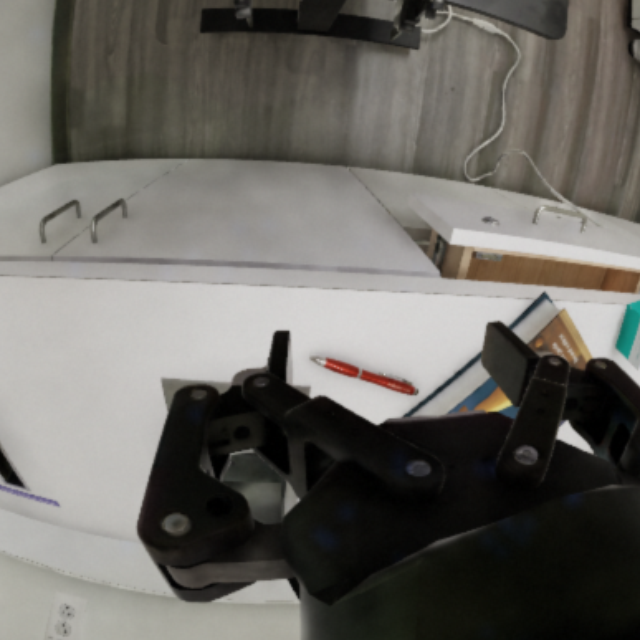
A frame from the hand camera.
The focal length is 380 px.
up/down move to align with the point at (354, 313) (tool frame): 7 centimeters down
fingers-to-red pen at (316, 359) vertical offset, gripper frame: 11 centimeters down
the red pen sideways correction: 3 centimeters to the left
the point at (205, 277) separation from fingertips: 23 centimeters
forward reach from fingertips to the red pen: 18 centimeters
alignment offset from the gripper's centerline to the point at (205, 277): 13 centimeters to the left; 3 centimeters down
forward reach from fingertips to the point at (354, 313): 18 centimeters
